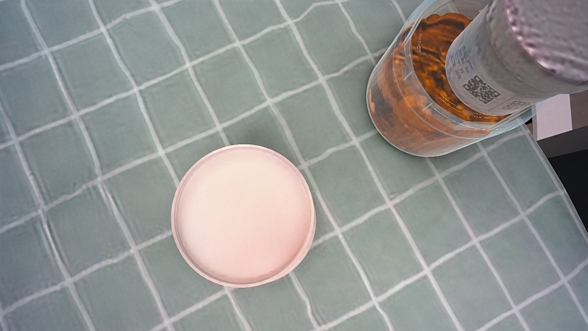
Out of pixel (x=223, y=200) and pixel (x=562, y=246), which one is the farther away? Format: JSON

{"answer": "pixel (x=562, y=246)"}

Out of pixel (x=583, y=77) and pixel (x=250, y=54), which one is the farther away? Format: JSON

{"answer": "pixel (x=250, y=54)"}

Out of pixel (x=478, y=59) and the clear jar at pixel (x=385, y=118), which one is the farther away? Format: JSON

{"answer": "clear jar at pixel (x=385, y=118)"}

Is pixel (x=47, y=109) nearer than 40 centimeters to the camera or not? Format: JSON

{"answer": true}

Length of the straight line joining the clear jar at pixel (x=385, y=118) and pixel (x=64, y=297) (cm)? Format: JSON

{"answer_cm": 21.9}

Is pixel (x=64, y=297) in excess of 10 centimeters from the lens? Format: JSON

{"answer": true}

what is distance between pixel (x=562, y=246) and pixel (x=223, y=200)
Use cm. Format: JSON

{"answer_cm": 23.2}

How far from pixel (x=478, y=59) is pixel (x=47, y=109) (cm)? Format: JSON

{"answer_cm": 24.7}

